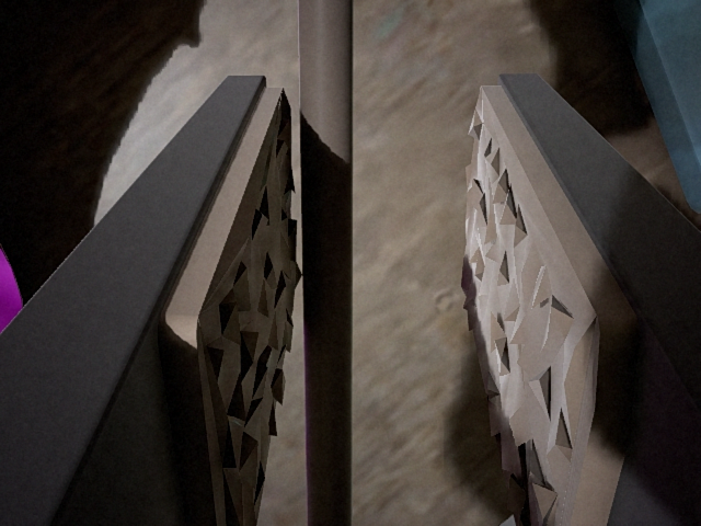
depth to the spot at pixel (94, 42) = 7.8 inches
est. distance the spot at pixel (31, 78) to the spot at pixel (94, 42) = 0.8 inches
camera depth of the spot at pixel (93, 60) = 7.8 inches
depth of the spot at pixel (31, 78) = 7.8 inches
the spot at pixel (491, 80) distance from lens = 7.8 inches
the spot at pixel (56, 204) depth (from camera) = 8.0 inches
